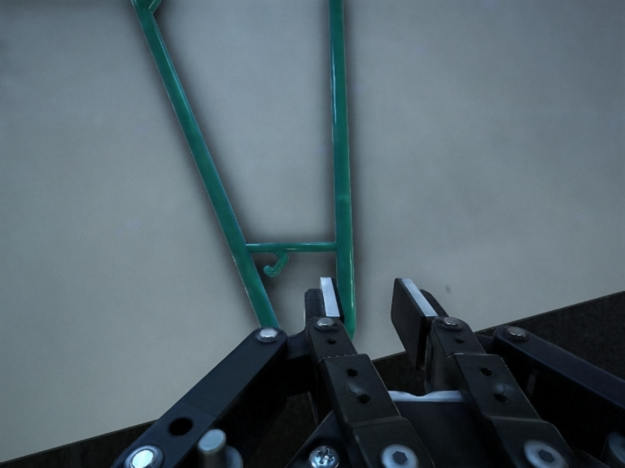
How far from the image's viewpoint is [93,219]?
0.647 ft

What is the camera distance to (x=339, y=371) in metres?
0.087

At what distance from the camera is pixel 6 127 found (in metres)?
0.206

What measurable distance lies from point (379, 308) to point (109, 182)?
6.44 inches

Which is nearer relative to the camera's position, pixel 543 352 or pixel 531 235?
pixel 543 352

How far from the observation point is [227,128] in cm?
21.3

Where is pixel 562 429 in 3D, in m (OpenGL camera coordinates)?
(0.068, -0.053, -0.099)

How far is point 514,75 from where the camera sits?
9.16 inches

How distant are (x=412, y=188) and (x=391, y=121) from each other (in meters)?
0.044

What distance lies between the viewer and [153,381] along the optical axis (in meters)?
0.181

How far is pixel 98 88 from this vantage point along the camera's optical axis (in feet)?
0.703

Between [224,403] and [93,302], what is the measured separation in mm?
139

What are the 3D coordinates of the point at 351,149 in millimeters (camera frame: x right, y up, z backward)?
(23, 50, -215)

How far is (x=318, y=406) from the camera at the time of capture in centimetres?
10.1

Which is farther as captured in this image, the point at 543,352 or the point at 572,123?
the point at 572,123

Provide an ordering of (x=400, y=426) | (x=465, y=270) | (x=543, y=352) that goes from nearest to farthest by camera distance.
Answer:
(x=400, y=426) < (x=543, y=352) < (x=465, y=270)

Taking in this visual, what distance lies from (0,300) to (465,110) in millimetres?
279
